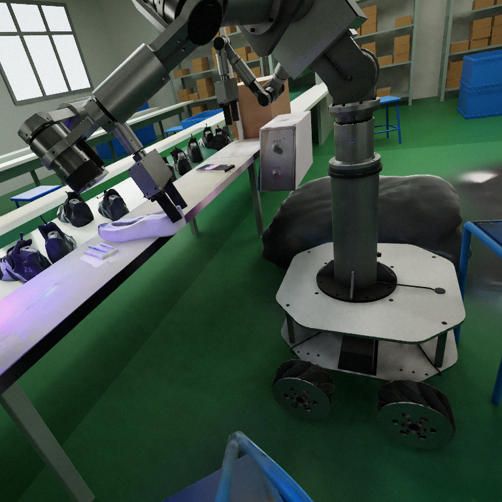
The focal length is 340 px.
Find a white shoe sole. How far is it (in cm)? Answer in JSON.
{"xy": [146, 227], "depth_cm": 91.5}
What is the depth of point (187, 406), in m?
1.217
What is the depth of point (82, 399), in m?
1.346
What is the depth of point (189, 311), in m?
1.708
